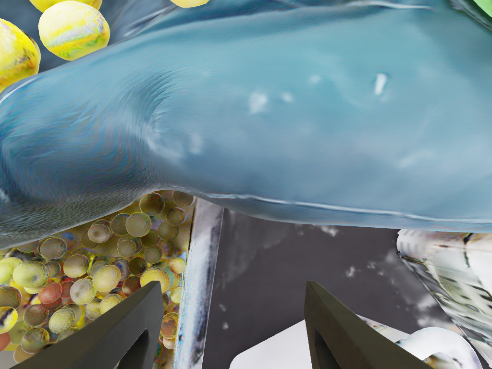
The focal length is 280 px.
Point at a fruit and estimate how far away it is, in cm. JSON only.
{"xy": [74, 41], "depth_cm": 13.4}
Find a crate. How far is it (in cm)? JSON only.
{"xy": [194, 339], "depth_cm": 25.3}
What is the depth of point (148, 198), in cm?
33.3
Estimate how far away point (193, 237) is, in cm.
27.3
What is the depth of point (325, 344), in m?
0.082
